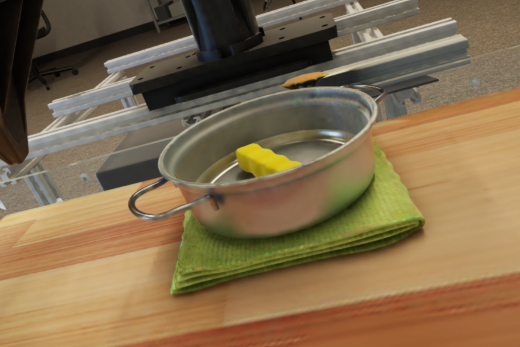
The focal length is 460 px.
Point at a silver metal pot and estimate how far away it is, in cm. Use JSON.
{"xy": [205, 155], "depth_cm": 23.6}
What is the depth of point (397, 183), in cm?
19.3
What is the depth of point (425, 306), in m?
0.143
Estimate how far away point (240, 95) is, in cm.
43.6
